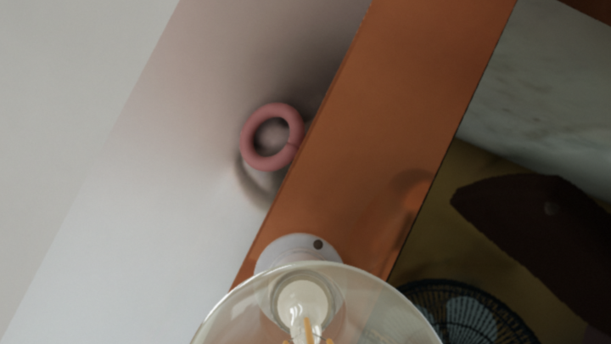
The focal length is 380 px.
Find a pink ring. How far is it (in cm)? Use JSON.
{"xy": [273, 160], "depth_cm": 29.8}
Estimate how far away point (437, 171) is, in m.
0.22
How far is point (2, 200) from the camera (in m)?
0.34
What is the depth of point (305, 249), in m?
0.21
